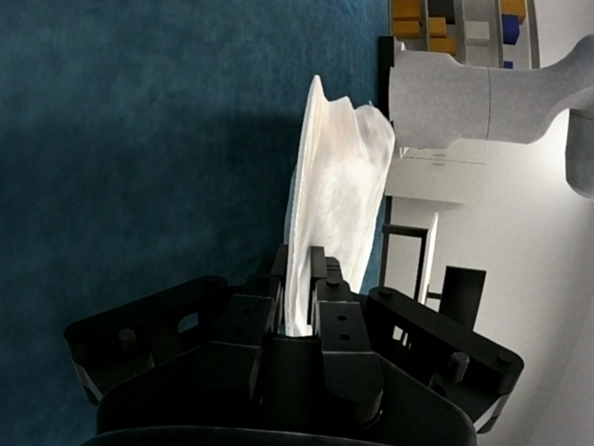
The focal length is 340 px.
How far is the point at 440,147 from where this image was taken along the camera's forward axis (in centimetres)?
45.6

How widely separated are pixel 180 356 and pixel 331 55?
11.23 inches

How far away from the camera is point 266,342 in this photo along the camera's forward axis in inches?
3.35

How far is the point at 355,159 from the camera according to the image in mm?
157

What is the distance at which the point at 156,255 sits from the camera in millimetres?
140

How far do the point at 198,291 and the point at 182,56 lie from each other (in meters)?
0.10

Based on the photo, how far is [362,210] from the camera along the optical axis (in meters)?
0.19

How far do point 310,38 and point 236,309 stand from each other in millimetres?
229

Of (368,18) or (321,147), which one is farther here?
(368,18)

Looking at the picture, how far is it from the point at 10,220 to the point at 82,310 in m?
0.04

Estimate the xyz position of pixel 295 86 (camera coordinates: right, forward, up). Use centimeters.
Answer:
(-0.1, 23.1, 10.0)

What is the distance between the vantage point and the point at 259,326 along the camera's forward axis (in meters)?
0.08

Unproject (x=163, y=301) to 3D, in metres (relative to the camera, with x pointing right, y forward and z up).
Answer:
(-0.042, 0.098, -0.025)

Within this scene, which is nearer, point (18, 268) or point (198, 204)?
point (18, 268)

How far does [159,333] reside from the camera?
0.09 meters

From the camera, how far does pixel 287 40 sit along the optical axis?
21.1 cm

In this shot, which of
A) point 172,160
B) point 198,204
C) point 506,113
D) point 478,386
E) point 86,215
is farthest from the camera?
point 506,113

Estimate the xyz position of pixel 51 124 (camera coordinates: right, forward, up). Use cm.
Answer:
(-8.2, 8.7, 3.1)

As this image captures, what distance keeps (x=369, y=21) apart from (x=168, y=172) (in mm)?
370

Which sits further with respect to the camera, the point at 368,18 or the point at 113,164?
the point at 368,18

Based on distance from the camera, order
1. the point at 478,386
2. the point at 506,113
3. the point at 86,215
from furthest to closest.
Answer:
the point at 506,113 → the point at 86,215 → the point at 478,386

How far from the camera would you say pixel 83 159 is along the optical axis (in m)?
0.10
